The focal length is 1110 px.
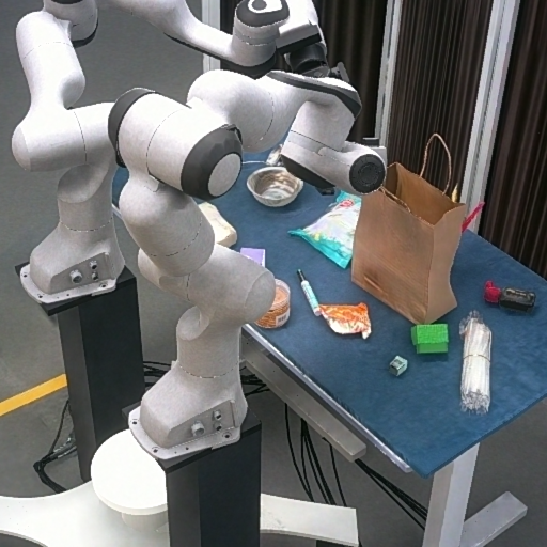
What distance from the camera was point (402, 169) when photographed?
7.472ft

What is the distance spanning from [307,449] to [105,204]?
102.9 cm

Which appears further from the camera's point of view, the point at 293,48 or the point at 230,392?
the point at 293,48

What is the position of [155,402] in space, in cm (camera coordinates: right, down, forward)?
(-21.3, 23.2, 199.4)

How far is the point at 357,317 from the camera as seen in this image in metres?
2.255

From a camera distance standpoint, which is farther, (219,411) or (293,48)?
(293,48)

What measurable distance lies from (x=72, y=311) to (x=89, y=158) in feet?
1.283

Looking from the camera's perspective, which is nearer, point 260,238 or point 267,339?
point 267,339

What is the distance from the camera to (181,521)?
88.67 inches

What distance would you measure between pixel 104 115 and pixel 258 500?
2.698ft

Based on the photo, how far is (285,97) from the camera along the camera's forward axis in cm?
172.3

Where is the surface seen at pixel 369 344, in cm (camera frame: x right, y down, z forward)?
(19.4, 14.4, 224.1)

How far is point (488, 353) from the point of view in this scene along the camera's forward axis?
2184mm

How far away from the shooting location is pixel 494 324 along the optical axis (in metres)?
2.294

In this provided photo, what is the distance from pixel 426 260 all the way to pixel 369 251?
16.8cm

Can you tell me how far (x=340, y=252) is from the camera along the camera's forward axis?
244.0 centimetres

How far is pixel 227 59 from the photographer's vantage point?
2397 mm

